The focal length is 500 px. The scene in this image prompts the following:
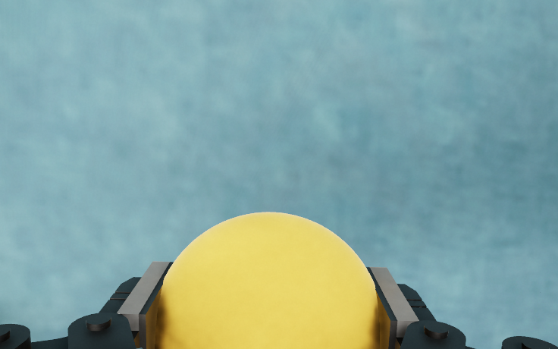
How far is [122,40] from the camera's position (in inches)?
8.21

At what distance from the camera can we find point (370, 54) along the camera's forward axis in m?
0.211

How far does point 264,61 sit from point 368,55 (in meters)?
0.044

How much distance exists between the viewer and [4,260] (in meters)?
0.225

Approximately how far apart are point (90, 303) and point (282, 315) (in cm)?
15.1

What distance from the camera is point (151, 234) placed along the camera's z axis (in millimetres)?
224

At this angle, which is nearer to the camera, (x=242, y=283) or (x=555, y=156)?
(x=242, y=283)

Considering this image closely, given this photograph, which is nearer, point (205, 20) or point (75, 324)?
point (75, 324)

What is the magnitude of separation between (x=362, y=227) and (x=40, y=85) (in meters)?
0.151

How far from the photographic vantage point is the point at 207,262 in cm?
11.9

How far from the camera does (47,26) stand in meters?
0.207

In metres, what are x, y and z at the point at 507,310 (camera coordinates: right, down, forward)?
(0.107, 0.063, 0.234)

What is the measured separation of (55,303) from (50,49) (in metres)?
0.112

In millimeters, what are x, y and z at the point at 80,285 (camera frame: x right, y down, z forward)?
(-90, 50, 228)

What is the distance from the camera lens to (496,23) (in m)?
0.210

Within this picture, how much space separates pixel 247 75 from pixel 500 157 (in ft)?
0.381

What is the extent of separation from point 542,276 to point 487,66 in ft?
0.328

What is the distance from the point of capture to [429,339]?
0.338 feet

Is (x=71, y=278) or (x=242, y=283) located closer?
(x=242, y=283)

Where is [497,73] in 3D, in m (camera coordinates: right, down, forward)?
(0.093, -0.043, 0.214)

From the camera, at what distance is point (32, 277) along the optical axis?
0.743 ft
